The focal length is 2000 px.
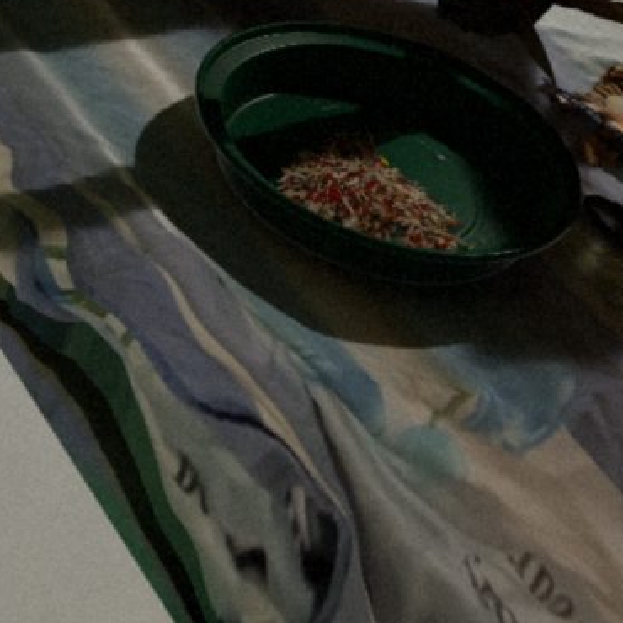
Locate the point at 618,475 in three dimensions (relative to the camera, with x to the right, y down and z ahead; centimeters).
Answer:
(24.0, 12.8, 157.6)

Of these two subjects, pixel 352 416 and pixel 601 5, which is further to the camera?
pixel 601 5

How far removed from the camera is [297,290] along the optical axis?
165.2cm

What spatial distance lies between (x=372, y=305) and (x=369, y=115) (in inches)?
11.85

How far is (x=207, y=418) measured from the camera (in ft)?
4.800

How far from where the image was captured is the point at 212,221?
1.698 metres

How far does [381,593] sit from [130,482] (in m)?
0.193

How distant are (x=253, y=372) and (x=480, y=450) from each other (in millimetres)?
187

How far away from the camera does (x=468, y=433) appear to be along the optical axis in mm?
1566

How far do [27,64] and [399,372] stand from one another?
1.536 ft

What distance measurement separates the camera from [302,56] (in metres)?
1.890

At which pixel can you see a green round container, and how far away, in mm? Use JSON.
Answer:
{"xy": [430, 103], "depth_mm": 1926}

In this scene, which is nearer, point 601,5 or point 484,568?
point 484,568

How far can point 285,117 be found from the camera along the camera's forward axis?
1.859m

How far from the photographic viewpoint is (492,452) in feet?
5.103

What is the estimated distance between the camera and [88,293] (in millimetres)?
1560

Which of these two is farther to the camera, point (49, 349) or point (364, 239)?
point (364, 239)

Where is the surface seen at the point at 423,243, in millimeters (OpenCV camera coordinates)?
(97, -59, 1735)
